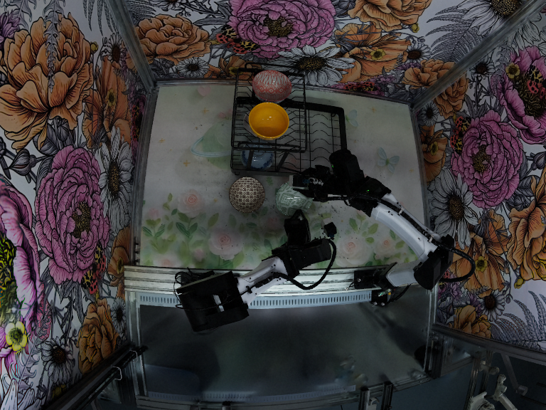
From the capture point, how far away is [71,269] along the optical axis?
50.6 cm

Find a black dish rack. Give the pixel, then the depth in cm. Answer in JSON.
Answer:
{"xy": [332, 109], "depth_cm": 97.5}

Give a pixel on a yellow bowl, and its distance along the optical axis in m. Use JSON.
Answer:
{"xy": [261, 120], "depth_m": 0.755}

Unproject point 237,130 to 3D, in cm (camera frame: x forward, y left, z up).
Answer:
(96.4, 13.2, 27.2)

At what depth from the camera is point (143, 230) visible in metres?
0.860

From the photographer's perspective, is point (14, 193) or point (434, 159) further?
point (434, 159)

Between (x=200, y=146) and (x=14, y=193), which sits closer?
(x=14, y=193)

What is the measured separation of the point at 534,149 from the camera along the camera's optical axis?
528 mm

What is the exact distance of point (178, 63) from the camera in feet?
2.934

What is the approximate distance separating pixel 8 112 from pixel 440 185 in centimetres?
136.1

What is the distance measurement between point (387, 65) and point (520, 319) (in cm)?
101.3

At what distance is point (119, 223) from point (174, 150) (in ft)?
1.067

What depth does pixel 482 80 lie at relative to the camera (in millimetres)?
703

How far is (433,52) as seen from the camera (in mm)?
761

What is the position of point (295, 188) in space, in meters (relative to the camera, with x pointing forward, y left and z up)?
(0.807, -0.067, 0.048)

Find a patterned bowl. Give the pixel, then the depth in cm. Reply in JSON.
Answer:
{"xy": [270, 87], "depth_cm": 78.2}

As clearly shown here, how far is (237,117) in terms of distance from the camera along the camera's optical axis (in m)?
0.973

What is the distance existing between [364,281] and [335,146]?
1.681ft

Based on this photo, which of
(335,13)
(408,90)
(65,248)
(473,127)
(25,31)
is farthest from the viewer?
(408,90)

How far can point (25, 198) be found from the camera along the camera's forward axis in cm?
35.0
